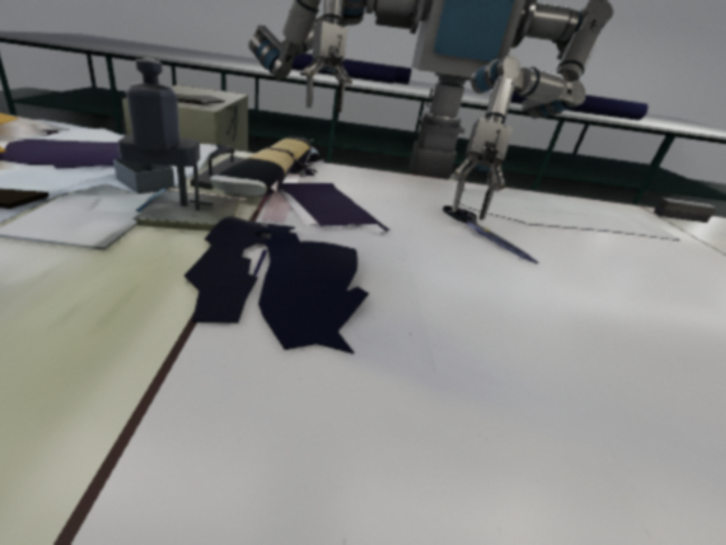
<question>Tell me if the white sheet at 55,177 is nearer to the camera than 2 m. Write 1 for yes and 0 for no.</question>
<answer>1</answer>
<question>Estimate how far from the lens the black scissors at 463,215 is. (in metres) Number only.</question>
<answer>0.995</answer>
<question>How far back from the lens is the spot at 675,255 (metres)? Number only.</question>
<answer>1.021</answer>
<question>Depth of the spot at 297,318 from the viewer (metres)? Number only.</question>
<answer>0.542</answer>
